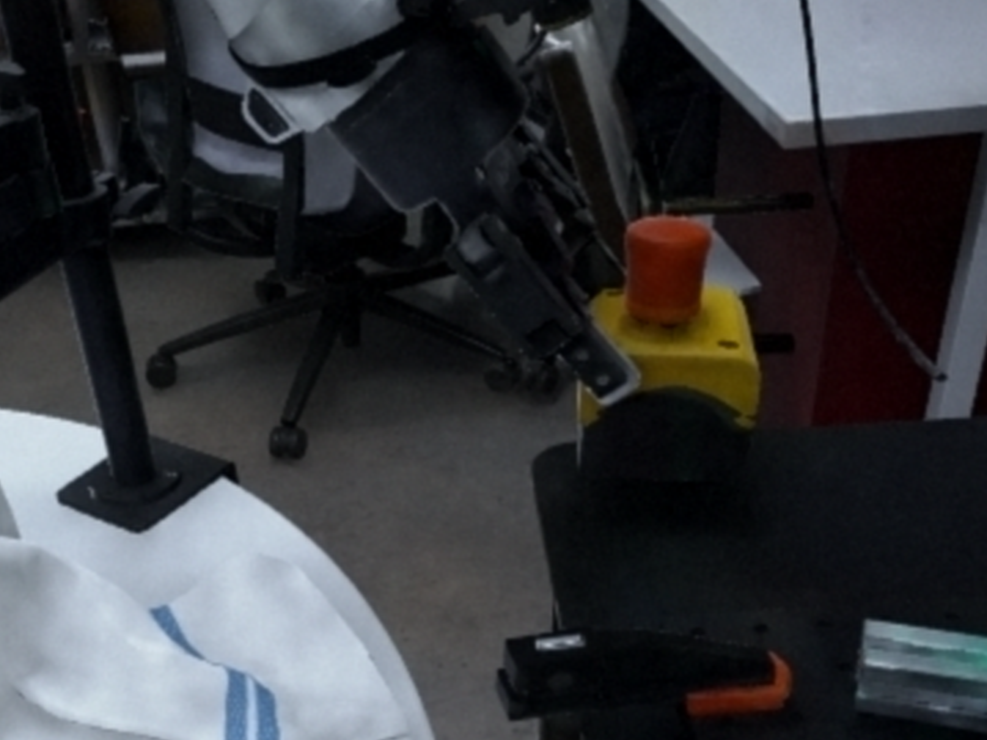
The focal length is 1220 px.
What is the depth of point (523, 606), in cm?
174.0
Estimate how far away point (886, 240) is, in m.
1.352
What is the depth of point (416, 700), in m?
0.592
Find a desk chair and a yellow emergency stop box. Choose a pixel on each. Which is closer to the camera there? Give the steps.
Desk chair: at (320, 243), depth ~ 209.9 cm
Yellow emergency stop box: at (705, 350), depth ~ 52.5 cm
Comparison: 52.5 < 209.9
Closer: yellow emergency stop box
